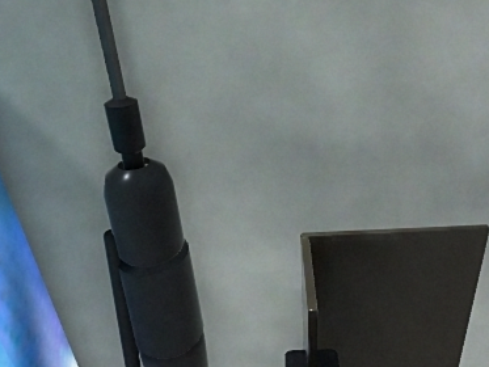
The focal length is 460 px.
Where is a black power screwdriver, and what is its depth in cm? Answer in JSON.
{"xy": [180, 346], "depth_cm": 23.6}
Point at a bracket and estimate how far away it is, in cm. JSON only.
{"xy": [409, 302], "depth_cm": 18.6}
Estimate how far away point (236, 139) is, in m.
0.214
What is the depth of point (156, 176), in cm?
19.9
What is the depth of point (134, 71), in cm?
19.7
